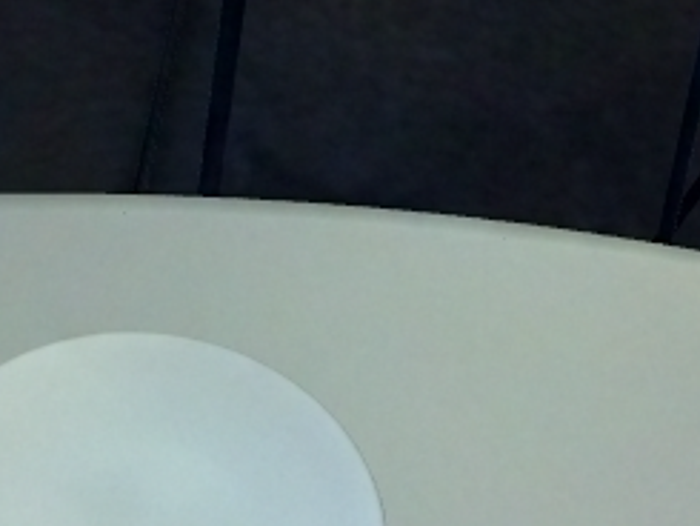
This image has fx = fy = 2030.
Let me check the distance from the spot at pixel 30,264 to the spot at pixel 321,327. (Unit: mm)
44
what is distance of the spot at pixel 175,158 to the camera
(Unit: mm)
1773
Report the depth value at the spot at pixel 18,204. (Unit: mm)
309
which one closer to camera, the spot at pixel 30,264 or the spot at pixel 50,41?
spot at pixel 30,264
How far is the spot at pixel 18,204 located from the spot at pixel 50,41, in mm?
1549
